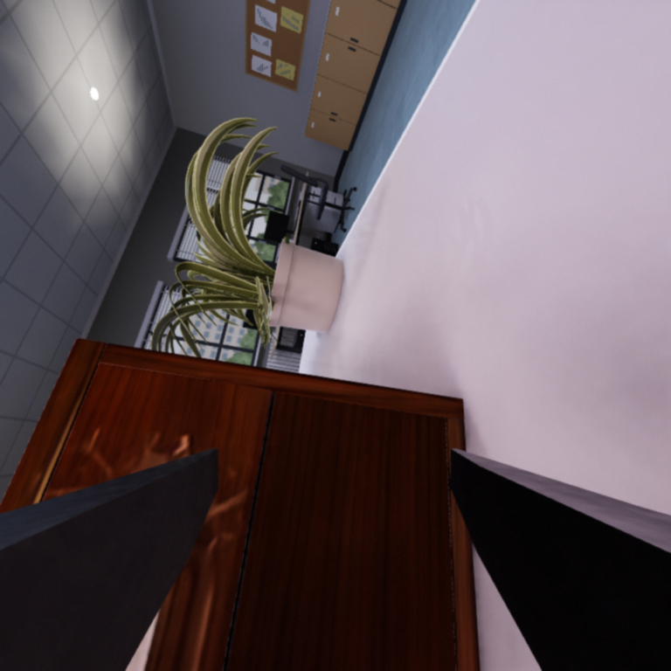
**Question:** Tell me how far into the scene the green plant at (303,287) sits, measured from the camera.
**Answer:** ~576 mm

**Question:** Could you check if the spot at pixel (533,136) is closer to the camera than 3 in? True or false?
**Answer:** false

